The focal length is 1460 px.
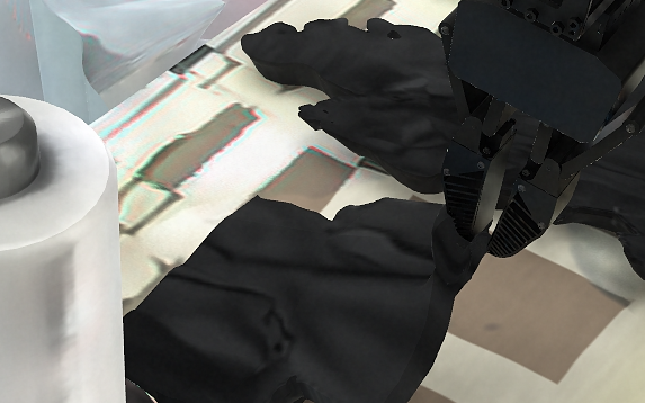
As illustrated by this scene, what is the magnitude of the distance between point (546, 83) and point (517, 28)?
28 mm

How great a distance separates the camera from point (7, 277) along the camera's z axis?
0.42 m

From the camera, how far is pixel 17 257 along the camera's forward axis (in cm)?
41.4

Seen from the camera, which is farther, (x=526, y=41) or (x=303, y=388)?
(x=303, y=388)

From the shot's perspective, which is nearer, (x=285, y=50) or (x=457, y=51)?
(x=457, y=51)

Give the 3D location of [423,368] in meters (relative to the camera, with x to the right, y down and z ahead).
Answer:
(0.049, 0.081, 0.706)

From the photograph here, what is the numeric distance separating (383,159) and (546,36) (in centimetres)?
32.9

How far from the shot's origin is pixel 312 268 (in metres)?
0.78

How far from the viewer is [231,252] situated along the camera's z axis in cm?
81.8

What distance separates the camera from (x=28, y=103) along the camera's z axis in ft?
1.53

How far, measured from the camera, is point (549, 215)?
69.9 centimetres

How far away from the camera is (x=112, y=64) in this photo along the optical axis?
124.4 centimetres

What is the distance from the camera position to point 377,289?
745mm

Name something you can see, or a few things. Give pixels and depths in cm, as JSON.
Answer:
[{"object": "black garment", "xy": [411, 131], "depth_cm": 96.7}]

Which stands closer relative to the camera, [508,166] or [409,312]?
[409,312]

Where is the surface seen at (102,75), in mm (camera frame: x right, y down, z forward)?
(-187, -107, 1244)

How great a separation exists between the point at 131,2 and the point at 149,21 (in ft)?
0.11

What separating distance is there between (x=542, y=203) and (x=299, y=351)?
0.478 feet
